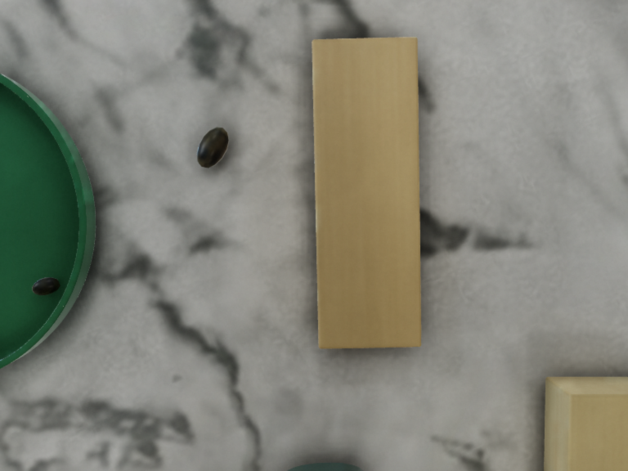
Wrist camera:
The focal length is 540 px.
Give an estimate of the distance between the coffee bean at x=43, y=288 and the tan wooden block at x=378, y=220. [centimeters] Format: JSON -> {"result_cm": 8.9}
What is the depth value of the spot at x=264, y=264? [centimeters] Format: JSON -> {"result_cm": 14.6}
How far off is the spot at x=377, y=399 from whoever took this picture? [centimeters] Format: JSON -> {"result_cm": 14.8}
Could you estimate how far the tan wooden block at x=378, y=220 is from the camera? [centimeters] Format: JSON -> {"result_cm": 13.0}
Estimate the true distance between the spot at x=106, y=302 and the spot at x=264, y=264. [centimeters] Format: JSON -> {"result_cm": 4.4}
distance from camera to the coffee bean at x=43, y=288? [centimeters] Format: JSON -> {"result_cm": 14.2}
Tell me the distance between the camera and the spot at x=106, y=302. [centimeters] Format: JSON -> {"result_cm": 14.7}
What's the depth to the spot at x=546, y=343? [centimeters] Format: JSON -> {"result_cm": 14.6}
